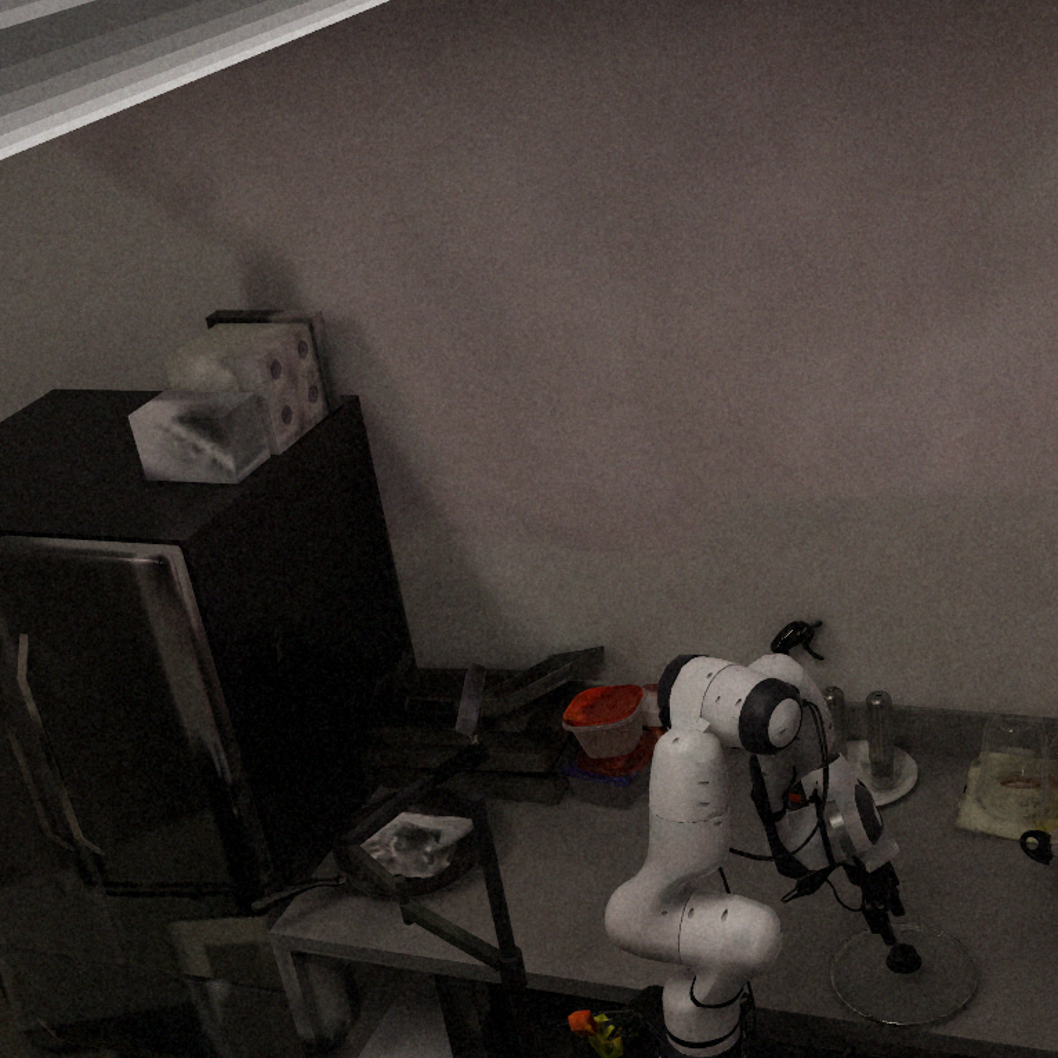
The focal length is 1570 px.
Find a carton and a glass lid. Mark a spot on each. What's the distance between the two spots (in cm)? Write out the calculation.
Carton: at (213, 446), depth ≈ 285.8 cm
Glass lid: at (935, 960), depth ≈ 264.4 cm
Gap across the image ≈ 155.1 cm
Depth gap = 285.8 - 264.4 = 21.4 cm
Total distance = √(gap across the image² + depth gap²) = √(155.1² + 21.4²) = 156.6 cm
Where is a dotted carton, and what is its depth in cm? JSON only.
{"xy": [264, 362], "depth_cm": 291.5}
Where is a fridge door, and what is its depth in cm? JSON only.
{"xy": [112, 699], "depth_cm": 283.6}
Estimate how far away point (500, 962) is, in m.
2.280
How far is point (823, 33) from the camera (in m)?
2.599
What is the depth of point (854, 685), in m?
3.215
